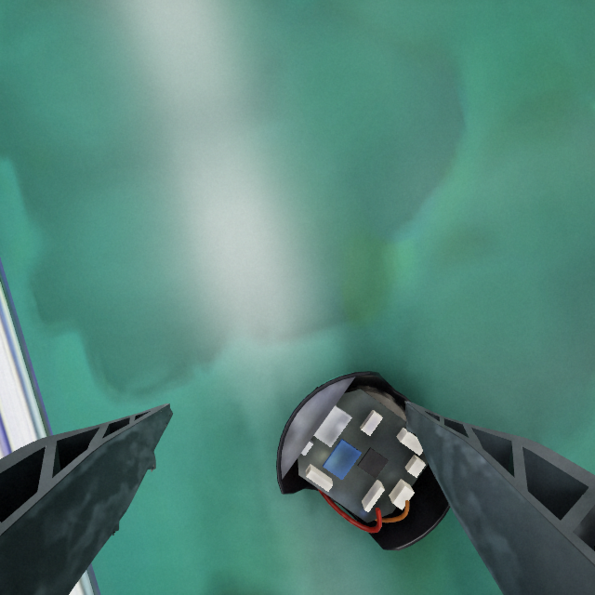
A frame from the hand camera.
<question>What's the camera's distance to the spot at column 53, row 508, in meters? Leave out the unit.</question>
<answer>0.061</answer>
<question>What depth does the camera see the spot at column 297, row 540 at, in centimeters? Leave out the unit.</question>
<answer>17.7</answer>
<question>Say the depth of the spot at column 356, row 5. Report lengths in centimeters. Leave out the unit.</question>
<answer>17.1</answer>
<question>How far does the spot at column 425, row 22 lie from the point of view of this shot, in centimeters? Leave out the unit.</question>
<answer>17.2</answer>
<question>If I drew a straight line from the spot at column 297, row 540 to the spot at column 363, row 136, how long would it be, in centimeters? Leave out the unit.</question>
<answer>22.2</answer>
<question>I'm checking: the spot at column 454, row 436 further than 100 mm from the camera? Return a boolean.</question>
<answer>false</answer>
